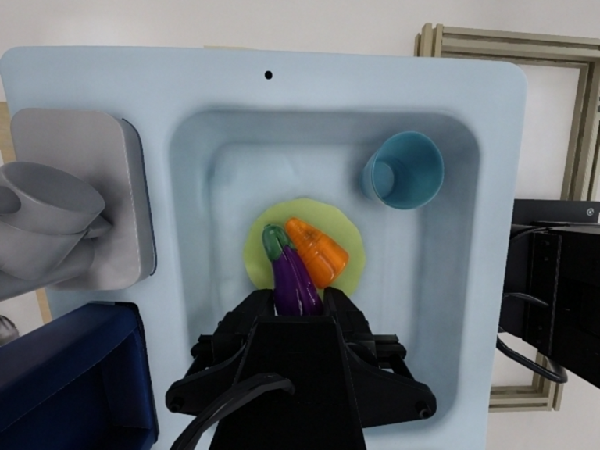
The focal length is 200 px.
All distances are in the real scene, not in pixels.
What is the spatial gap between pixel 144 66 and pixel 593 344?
1.015 ft

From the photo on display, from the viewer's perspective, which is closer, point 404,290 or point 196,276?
point 196,276

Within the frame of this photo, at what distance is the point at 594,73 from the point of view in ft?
0.773

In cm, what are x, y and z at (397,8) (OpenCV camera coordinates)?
(11.3, -25.1, 23.0)

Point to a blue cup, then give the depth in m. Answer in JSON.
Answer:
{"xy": [420, 178], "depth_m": 0.118}

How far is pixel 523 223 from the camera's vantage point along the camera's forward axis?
0.239 metres

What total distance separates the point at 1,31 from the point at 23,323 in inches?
12.91

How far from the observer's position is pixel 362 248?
0.143 meters

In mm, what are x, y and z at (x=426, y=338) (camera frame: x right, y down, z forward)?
(92, 83, 145)

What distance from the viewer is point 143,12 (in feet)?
0.713

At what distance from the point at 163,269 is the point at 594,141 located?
460 millimetres

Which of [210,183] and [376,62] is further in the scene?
[210,183]

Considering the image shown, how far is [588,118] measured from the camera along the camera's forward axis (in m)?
0.240

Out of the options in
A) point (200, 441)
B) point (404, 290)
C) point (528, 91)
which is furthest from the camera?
point (528, 91)

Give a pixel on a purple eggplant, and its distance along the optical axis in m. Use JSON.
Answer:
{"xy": [281, 252], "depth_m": 0.119}

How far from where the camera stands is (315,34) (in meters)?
0.229

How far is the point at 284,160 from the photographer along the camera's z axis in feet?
0.474

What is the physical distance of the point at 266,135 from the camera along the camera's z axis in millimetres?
123

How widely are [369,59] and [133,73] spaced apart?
106 millimetres
